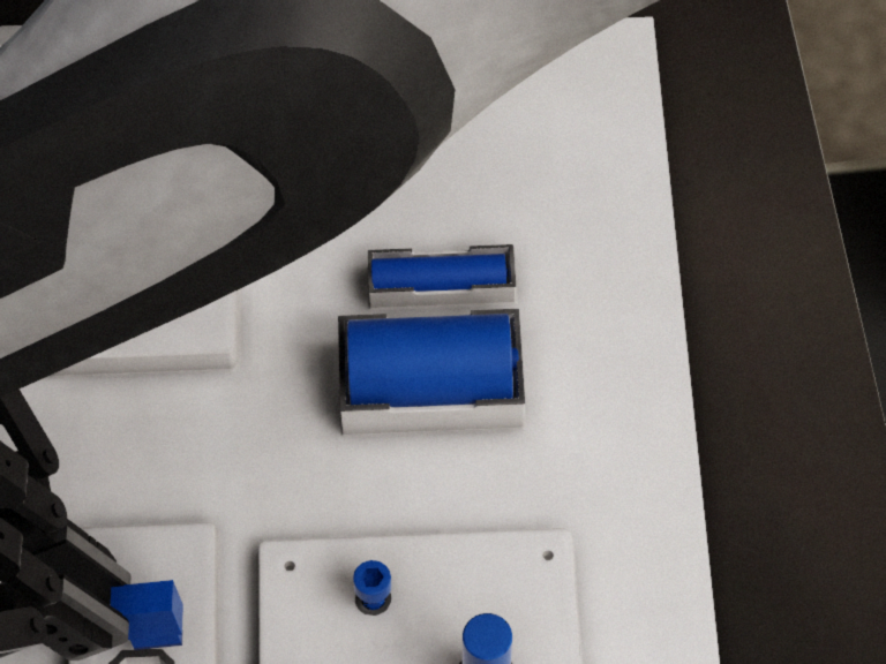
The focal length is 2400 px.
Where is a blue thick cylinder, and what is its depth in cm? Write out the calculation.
Pixel: (377, 371)
Edges: (348, 364), (519, 357)
Span in the image = √((519 - 348)² + (364 - 357)²) = 171 px
Real span ≈ 6.2 cm
Distance from the camera = focal length · real span / span in the image = 2400 · 6.2 / 171 = 87.0 cm
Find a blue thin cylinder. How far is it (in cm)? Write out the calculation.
Pixel: (452, 279)
Edges: (371, 276), (507, 270)
Span in the image = √((507 - 371)² + (276 - 270)²) = 136 px
Real span ≈ 5.0 cm
Distance from the camera = focal length · real span / span in the image = 2400 · 5.0 / 136 = 88.2 cm
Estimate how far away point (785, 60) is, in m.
0.955
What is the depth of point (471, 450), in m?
0.866
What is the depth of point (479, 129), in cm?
93.2
